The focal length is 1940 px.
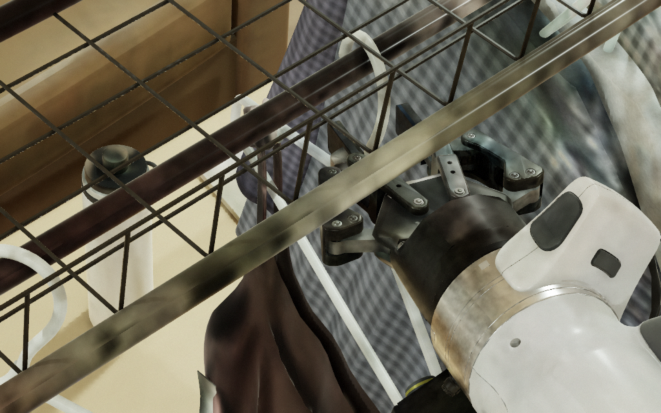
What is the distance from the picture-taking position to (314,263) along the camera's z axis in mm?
1322

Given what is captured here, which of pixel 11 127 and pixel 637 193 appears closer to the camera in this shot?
pixel 637 193

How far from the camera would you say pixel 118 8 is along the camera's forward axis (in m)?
2.673

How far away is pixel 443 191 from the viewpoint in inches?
43.33

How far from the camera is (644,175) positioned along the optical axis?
1.293 meters

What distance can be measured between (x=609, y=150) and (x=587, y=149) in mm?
17

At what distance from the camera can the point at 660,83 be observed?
136.7 centimetres

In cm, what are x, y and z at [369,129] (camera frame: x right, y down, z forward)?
(3.2, -6.2, 157.3)

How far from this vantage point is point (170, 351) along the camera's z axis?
2.253m

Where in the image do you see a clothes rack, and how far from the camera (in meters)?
(206,284), 0.923 meters

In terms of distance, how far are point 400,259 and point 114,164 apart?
3.489ft

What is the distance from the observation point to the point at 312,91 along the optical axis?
1.109 meters

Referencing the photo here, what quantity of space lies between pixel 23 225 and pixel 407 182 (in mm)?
249

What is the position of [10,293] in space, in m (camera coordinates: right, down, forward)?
(-0.379, 0.104, 2.302)

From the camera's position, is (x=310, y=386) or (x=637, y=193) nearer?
(x=637, y=193)

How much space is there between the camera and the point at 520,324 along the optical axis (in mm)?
972

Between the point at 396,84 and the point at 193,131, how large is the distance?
1.031 meters

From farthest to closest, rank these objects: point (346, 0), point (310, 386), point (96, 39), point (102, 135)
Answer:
point (102, 135) > point (346, 0) > point (310, 386) > point (96, 39)
